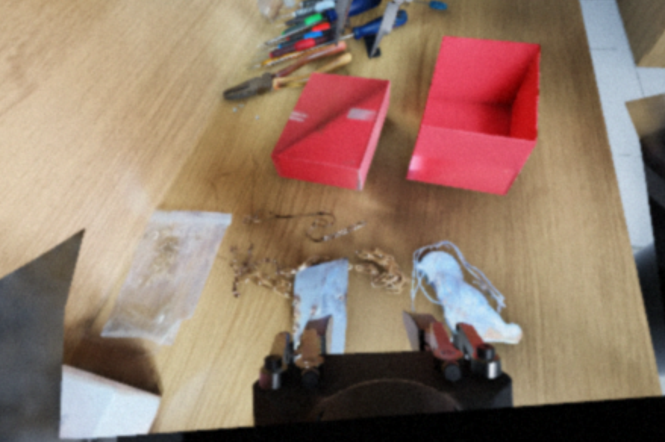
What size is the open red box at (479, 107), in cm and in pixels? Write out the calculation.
True size ≈ 15.0 cm
Opposite edges: (466, 188), (491, 39)
Apparent size = √((491 - 466)² + (188 - 39)²) = 151 px
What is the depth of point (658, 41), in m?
1.286
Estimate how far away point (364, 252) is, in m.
0.307
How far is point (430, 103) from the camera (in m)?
0.400
